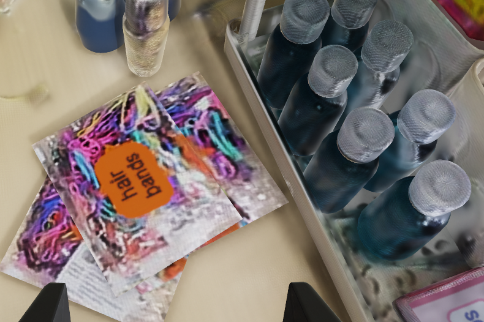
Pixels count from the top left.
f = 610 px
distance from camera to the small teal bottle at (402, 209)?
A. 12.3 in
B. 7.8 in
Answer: A
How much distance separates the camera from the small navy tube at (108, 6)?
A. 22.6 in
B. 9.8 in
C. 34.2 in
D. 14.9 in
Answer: D
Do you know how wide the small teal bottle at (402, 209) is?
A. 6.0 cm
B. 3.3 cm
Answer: B
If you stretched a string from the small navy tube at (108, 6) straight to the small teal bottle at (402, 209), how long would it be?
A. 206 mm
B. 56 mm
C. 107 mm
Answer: A
